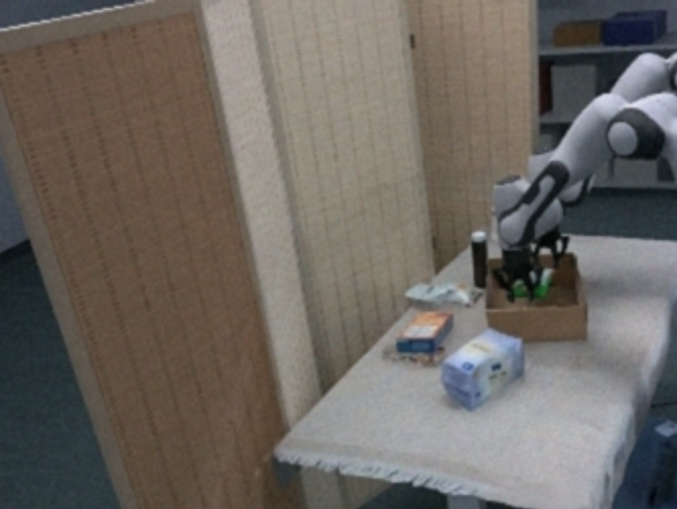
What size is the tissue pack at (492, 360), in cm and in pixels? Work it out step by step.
Physical size ≈ 23.0 cm
Edge pixels: (447, 393), (522, 340)
Size in the image = √((522 - 447)² + (393 - 340)²) = 92 px
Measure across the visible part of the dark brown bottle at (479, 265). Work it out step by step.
Physical size ≈ 14.8 cm
Edge pixels: (479, 242), (479, 288)
Size in the image = 288 - 242 = 46 px
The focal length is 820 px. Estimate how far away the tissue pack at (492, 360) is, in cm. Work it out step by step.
Depth = focal length × physical size / size in the image = 820 × 23.0 / 92 = 205.0 cm
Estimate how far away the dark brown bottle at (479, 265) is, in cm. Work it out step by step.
Depth = focal length × physical size / size in the image = 820 × 14.8 / 46 = 263.8 cm
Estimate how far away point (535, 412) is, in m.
1.878
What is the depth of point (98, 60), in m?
1.339
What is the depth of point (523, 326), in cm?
214.7
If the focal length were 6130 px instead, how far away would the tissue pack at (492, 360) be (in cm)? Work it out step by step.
Depth = focal length × physical size / size in the image = 6130 × 23.0 / 92 = 1532.5 cm
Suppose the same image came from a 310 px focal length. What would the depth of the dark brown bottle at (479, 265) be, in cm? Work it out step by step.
Depth = focal length × physical size / size in the image = 310 × 14.8 / 46 = 99.7 cm
